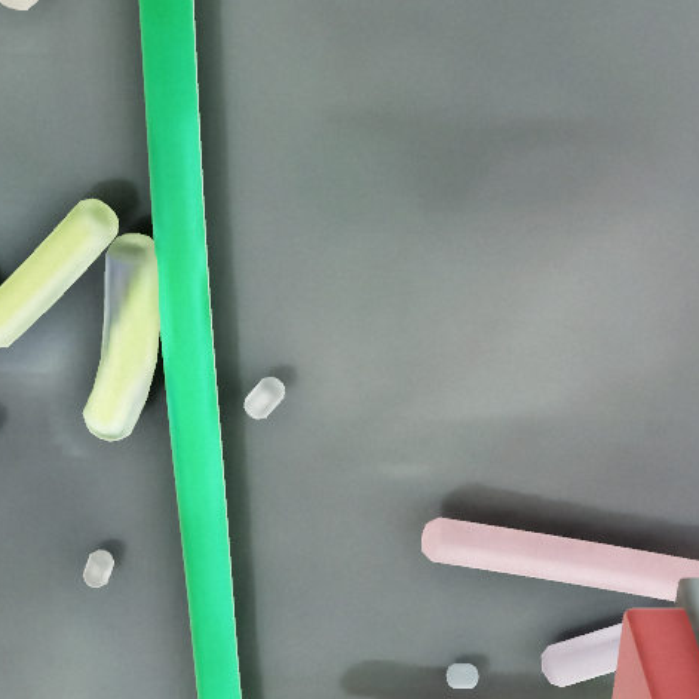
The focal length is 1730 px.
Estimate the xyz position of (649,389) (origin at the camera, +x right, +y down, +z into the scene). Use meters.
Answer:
(0.043, 0.006, 0.251)

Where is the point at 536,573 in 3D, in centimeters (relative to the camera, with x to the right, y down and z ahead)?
(2.7, 3.3, 25.7)

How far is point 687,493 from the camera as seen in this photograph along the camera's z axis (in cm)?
26.1

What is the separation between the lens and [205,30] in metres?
0.222

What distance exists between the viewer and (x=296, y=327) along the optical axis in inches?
9.61

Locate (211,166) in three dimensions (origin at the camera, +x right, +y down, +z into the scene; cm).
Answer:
(-1.8, -2.4, 23.1)

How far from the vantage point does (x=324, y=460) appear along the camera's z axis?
0.838 ft

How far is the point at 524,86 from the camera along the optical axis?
22.8 centimetres

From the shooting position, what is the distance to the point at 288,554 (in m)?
0.264

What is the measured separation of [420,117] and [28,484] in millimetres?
81

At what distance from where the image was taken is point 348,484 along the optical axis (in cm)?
25.8

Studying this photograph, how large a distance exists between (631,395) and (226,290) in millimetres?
60

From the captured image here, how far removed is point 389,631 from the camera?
27.2cm

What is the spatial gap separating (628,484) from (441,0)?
0.264 ft

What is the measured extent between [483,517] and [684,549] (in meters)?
0.031

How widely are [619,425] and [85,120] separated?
8.9cm

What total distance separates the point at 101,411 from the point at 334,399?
3.4 cm

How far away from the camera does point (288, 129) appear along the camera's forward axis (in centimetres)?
22.9
